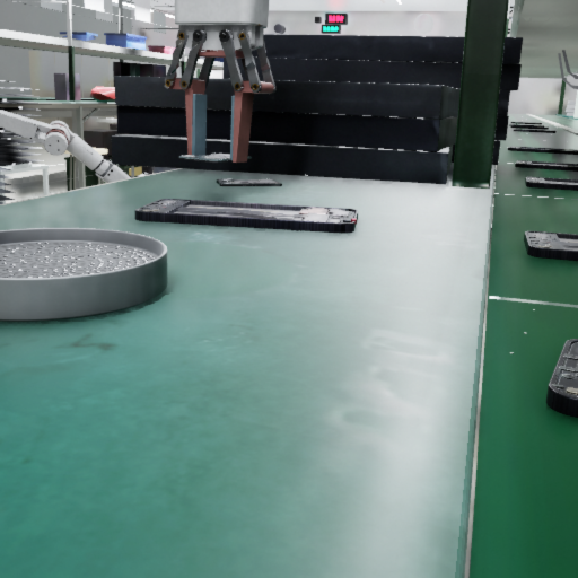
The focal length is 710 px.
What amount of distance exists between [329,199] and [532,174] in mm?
591

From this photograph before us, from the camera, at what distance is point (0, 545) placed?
0.153 metres

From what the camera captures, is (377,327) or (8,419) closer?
(8,419)

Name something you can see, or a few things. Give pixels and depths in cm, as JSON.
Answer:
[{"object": "black tray", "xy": [426, 97], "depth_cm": 82.5}, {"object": "round grey tray", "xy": [34, 264], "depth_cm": 34.7}]

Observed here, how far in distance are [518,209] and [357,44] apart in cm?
51.5

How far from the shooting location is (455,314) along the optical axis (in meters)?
0.333

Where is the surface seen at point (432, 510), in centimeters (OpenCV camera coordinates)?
(3.5, 5.4, 17.2)

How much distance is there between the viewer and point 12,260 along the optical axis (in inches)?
13.96

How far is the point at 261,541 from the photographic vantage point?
0.519ft

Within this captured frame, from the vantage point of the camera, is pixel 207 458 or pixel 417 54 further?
pixel 417 54

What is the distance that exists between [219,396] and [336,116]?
68.4 cm

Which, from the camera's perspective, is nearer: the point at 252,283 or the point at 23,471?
the point at 23,471

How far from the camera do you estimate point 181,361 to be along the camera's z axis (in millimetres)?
262

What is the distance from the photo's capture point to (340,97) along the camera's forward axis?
85.5cm

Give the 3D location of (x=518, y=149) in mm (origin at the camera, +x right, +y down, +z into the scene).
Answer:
(554, -336, 1701)

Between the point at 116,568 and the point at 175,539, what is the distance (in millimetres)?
15

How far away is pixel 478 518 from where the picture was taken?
0.193 m

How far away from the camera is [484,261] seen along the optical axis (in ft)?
1.465
